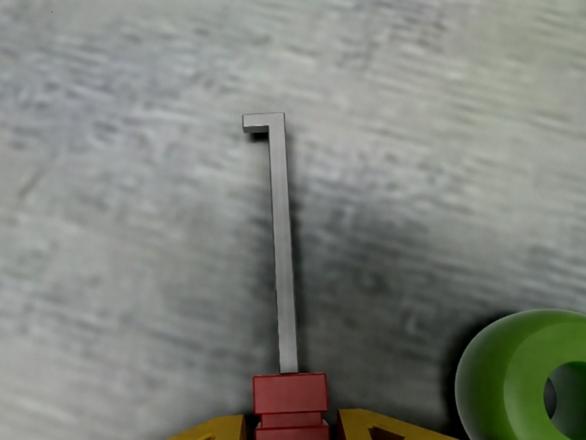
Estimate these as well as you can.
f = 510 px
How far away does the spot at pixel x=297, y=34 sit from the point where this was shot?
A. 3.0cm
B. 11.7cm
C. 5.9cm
B. 11.7cm
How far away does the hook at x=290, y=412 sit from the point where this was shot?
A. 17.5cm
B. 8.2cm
B. 8.2cm
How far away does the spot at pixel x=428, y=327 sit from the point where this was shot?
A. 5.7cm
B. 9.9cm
B. 9.9cm
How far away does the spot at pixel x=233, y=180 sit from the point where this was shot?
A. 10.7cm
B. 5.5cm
A. 10.7cm
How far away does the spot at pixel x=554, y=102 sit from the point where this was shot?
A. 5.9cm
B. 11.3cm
B. 11.3cm
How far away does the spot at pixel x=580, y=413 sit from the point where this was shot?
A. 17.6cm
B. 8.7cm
B. 8.7cm
